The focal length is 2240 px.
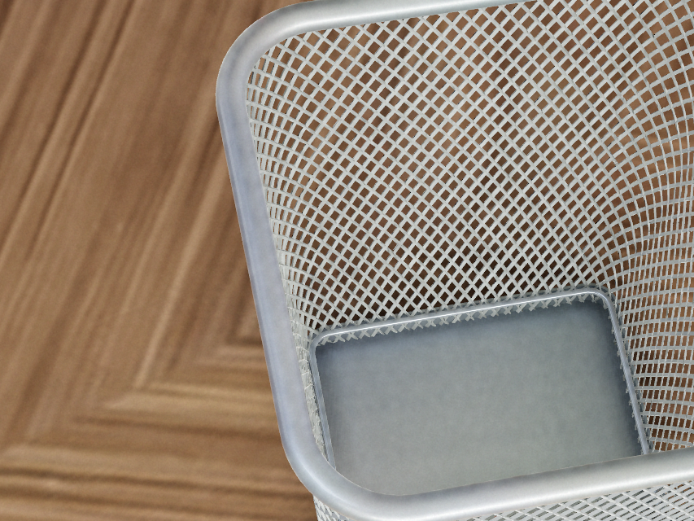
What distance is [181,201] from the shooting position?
1.643 feet

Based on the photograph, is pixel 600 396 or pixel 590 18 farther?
pixel 600 396

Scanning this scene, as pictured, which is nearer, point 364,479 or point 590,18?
point 590,18

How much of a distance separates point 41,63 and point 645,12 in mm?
162

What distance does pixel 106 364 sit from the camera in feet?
1.59

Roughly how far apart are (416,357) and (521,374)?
23 mm

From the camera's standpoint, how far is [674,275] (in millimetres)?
449

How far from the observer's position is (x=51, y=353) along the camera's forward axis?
0.48m

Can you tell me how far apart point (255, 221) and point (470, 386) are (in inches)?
4.68

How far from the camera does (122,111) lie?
0.51 m

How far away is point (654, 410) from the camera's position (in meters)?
0.48

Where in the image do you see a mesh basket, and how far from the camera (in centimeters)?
(343, 404), 47.8 centimeters

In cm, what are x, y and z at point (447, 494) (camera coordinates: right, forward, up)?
(1.6, 35.2, -3.7)

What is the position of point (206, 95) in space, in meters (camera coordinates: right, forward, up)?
(-0.032, 0.513, 0.038)

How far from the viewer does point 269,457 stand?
1.558 ft

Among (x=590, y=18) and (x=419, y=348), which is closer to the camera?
(x=590, y=18)

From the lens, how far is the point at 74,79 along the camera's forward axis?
51.4 cm

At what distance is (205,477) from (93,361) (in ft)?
0.12
